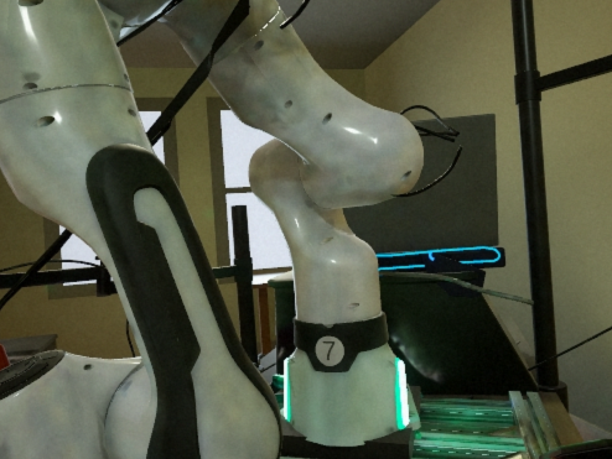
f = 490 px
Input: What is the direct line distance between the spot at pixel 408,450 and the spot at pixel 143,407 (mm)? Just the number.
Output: 346
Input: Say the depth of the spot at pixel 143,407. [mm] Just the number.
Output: 330
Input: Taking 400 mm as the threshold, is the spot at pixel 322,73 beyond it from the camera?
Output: yes
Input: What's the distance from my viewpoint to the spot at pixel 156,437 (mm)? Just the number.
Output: 301
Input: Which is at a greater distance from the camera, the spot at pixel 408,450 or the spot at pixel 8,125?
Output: spot at pixel 408,450
